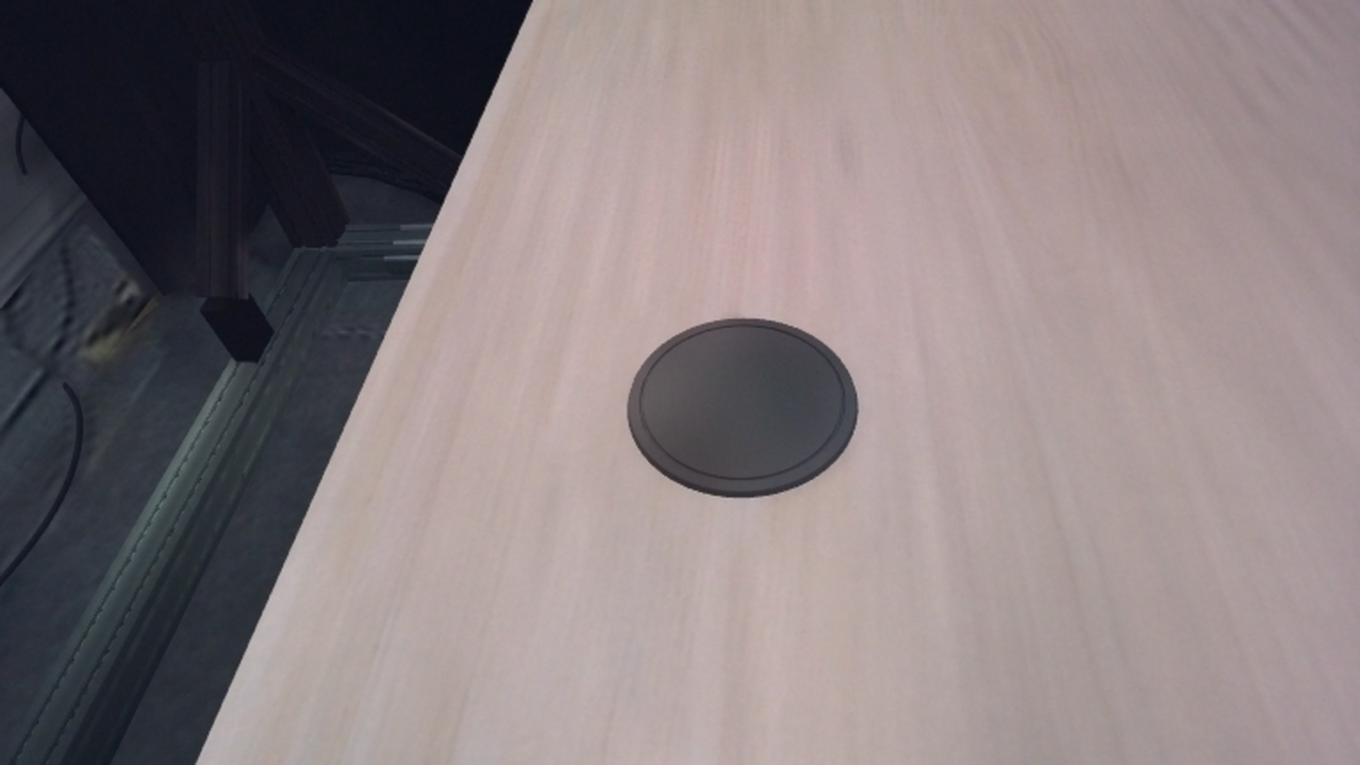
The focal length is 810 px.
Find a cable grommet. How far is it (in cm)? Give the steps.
Location: (735, 432)
Edges: (626, 408), (858, 408)
Size in pixels = 858 - 626 = 232 px
Physical size ≈ 4.9 cm
Distance = focal length * physical size / size in pixels = 810 * 4.9 / 232 = 17.1 cm
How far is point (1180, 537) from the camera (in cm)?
14.8
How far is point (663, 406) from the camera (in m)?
0.175
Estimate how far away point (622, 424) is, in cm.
17.6
